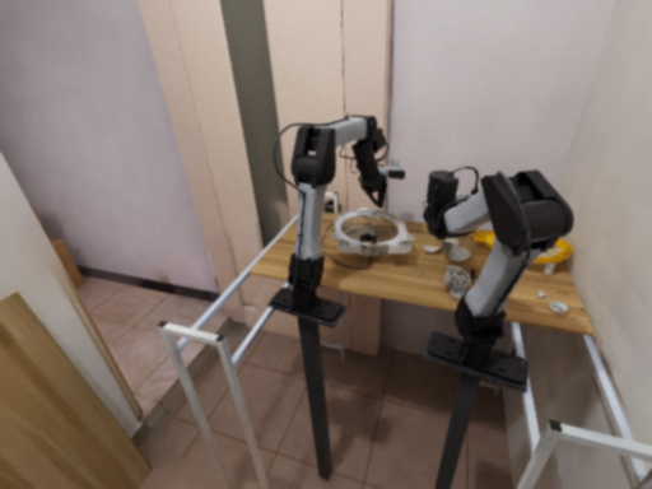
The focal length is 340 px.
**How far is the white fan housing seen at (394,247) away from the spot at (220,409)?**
129.0 centimetres

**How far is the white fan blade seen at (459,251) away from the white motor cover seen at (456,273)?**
15.5 centimetres

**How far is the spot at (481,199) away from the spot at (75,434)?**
149.8 centimetres

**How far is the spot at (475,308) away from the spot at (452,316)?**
113.1 centimetres

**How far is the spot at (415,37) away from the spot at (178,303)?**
206.4 centimetres

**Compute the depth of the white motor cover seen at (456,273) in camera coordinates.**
99.5 centimetres

